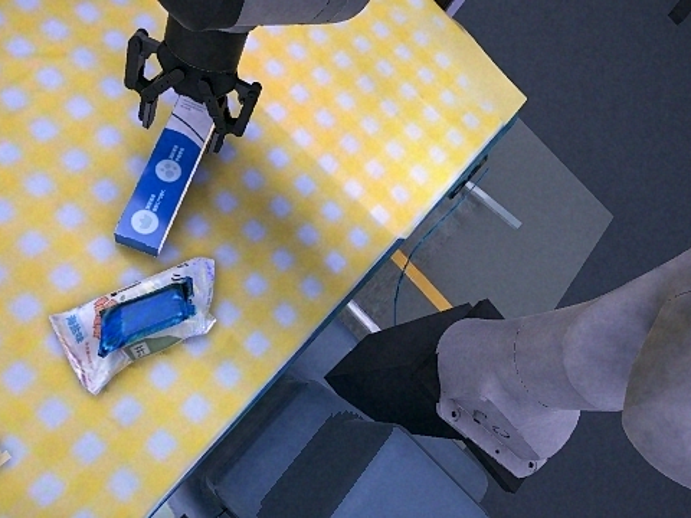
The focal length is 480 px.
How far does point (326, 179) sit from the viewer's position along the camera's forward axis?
0.71m

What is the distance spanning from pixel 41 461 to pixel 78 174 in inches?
13.07

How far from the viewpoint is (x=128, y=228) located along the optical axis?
0.54 metres

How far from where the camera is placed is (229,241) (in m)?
0.63

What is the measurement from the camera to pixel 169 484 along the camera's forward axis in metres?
0.53

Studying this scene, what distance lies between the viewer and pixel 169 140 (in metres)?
0.59

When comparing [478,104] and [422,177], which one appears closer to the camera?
[422,177]

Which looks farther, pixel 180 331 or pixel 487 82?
pixel 487 82

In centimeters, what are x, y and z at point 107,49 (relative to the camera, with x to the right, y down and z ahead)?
(-32.6, -28.7, 63.8)

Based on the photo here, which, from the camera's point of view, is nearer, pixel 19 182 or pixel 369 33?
pixel 19 182

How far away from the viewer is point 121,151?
23.92 inches

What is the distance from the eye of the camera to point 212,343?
23.03 inches

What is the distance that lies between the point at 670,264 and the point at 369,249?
0.36 m

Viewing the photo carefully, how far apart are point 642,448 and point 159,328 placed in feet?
1.47

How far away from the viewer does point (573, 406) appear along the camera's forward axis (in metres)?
0.52

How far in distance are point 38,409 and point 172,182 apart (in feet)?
0.96

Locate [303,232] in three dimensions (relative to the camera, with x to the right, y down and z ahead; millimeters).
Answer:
(-60, -37, 671)

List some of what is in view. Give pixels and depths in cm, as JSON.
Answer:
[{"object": "blue small packet", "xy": [138, 314], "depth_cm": 50.7}]
